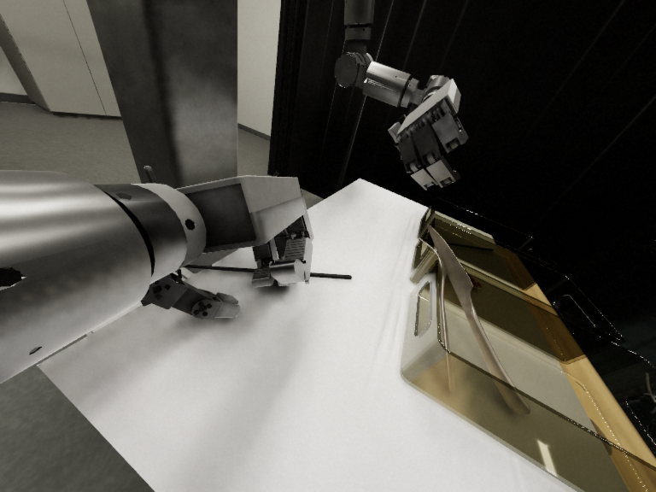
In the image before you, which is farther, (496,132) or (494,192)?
(494,192)

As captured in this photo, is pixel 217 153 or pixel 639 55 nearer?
pixel 217 153

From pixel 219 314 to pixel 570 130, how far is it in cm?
176.7

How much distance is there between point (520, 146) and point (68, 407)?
2188 millimetres

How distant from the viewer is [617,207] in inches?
42.90

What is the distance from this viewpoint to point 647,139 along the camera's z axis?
95.2 centimetres

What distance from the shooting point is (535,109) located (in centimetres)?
103.9

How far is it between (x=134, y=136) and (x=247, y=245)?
1.436ft

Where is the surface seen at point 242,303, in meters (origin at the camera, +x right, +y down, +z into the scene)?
(-0.101, 0.068, 0.232)

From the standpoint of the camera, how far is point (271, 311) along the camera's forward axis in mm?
234

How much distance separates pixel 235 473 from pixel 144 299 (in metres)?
0.14

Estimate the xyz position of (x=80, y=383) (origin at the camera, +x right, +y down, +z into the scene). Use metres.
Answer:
(-0.185, 0.103, 0.147)

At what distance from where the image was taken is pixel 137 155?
1.217 ft

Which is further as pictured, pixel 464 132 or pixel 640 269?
pixel 640 269

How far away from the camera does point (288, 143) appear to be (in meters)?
1.49

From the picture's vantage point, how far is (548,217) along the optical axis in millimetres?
1233

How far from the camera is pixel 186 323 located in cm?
19.9

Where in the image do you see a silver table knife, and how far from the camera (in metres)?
(465,286), 0.248 metres
